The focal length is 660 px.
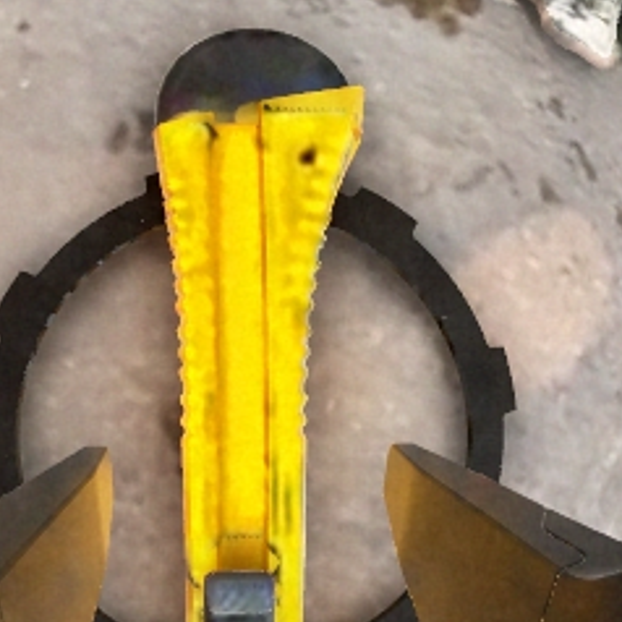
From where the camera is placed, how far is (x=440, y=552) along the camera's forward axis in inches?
3.45

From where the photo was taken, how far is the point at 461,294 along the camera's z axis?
14.4 cm

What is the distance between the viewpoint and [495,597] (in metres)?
0.073

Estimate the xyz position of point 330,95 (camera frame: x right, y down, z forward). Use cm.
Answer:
(0.5, -4.4, 13.1)

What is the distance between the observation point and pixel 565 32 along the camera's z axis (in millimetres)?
157

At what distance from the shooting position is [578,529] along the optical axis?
0.240 ft

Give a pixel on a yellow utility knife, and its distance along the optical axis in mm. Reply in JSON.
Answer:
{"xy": [283, 126], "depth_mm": 128}

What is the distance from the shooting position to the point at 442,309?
0.470 feet

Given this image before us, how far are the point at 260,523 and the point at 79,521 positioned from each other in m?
0.047

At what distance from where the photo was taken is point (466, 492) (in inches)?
3.36

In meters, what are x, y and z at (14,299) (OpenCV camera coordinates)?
(-0.062, -0.004, 0.129)

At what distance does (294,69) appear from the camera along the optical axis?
0.131m
